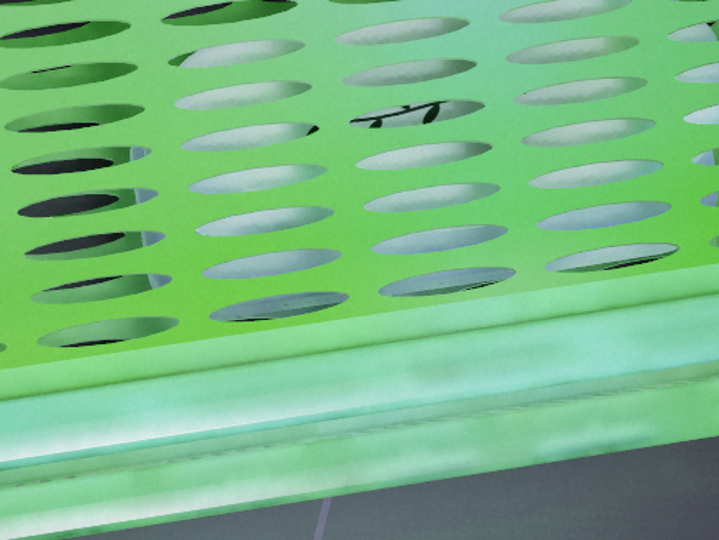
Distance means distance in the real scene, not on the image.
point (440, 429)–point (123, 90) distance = 5.7 inches
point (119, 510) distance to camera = 32.9 inches
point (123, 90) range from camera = 30.0 inches
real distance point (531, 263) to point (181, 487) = 5.1 inches
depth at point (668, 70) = 30.6 inches
